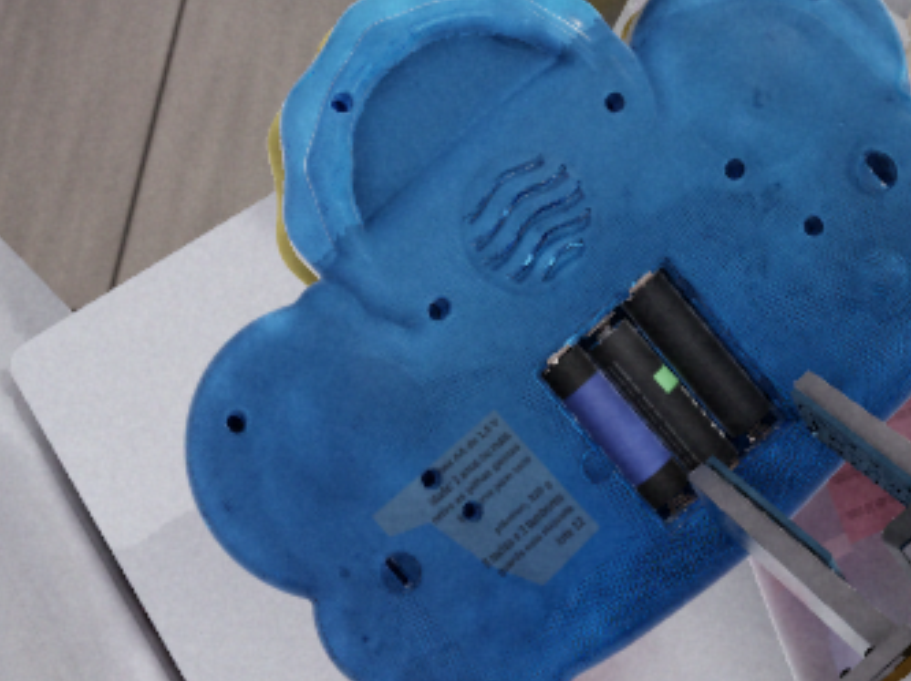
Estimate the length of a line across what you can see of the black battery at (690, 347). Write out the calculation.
Physical size ≈ 4.9 cm
Opposite edges: (640, 288), (754, 424)
Size in pixels = √((754 - 640)² + (424 - 288)²) = 177 px
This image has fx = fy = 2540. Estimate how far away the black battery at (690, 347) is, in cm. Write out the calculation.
Depth = focal length · physical size / size in pixels = 2540 · 4.9 / 177 = 70.3 cm
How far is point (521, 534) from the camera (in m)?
0.69
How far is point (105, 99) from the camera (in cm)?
225.8
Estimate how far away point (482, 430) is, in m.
0.69
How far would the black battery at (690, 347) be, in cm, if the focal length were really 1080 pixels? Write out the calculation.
Depth = focal length · physical size / size in pixels = 1080 · 4.9 / 177 = 29.9 cm
